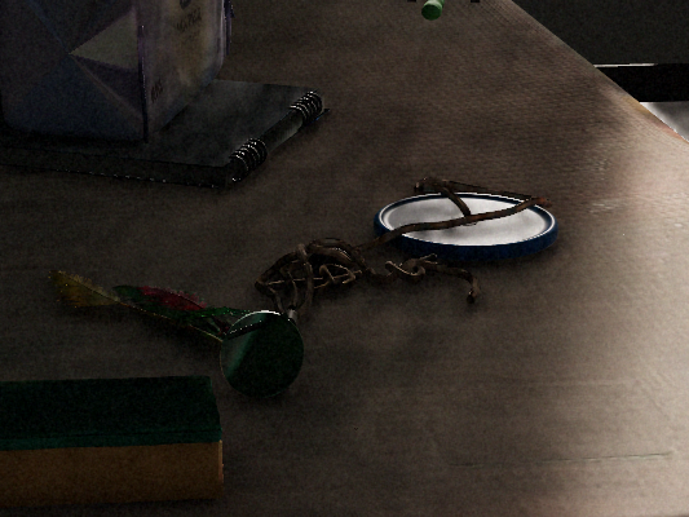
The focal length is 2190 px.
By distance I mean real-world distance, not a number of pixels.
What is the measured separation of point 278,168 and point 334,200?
77mm

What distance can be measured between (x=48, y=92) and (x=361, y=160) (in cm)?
20.4

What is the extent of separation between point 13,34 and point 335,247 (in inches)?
10.80

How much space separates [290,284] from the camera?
3.777 feet

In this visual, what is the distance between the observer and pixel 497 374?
105.8cm

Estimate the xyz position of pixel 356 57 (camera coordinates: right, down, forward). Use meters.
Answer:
(0.009, -0.155, 1.685)

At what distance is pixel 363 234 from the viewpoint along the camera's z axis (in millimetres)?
1261

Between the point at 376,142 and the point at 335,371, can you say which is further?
the point at 376,142

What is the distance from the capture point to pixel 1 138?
1.386m

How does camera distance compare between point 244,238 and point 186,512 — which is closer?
point 186,512

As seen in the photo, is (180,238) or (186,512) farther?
(180,238)

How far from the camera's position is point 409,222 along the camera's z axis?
1256mm

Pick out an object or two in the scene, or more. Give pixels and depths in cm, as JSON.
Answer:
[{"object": "tangled brown rope", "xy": [462, 206], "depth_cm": 126.8}, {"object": "kitchen sponge", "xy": [89, 424], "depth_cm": 90.8}]

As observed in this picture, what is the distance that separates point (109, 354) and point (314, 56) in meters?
0.655

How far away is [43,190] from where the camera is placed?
4.380 ft

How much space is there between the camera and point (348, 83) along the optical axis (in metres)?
1.606

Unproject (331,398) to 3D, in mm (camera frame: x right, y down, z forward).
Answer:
(-6, 66, 1023)

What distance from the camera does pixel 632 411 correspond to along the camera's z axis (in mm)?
1013
